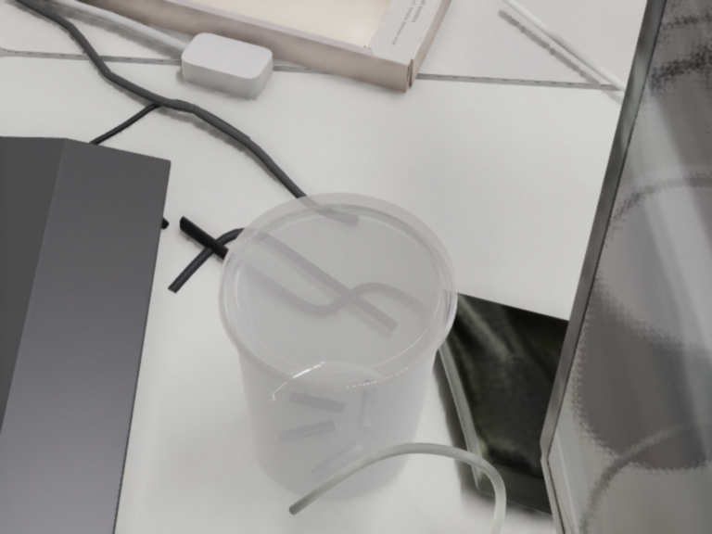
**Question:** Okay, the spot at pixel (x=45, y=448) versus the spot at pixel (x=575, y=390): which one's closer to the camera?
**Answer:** The spot at pixel (x=575, y=390)

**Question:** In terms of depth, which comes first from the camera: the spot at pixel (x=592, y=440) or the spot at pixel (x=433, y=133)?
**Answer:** The spot at pixel (x=592, y=440)

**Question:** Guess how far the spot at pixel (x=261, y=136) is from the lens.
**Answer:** 87.2 centimeters

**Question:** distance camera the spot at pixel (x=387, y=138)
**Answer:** 87.5 centimeters

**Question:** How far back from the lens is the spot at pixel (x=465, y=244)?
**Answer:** 82.4 centimeters

